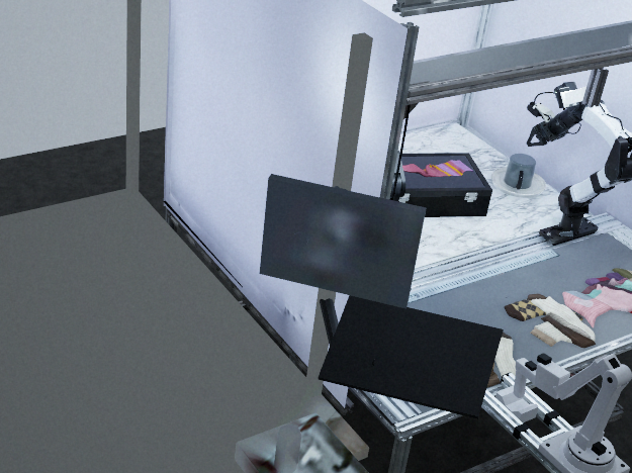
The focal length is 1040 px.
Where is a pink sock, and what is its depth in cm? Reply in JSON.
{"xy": [619, 301], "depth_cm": 301.3}
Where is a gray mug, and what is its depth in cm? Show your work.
Location: (518, 165)
Endpoints: (515, 188), (524, 153)
Span in pixels = √((524 - 515)² + (188 - 153)²) = 36 px
True span ≈ 12.6 cm
Distance = focal length × true span / span in pixels = 1040 × 12.6 / 36 = 364.0 cm
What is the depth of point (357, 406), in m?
3.664
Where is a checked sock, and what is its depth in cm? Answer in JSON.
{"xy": [519, 311], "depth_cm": 292.6}
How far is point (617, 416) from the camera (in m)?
3.559
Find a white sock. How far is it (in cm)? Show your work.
Location: (577, 326)
Endpoints: (528, 295), (593, 332)
Span in pixels = √((593 - 528)² + (332 - 295)²) = 75 px
True span ≈ 21.5 cm
Distance = focal length × true span / span in pixels = 1040 × 21.5 / 75 = 298.1 cm
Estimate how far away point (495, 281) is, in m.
3.056
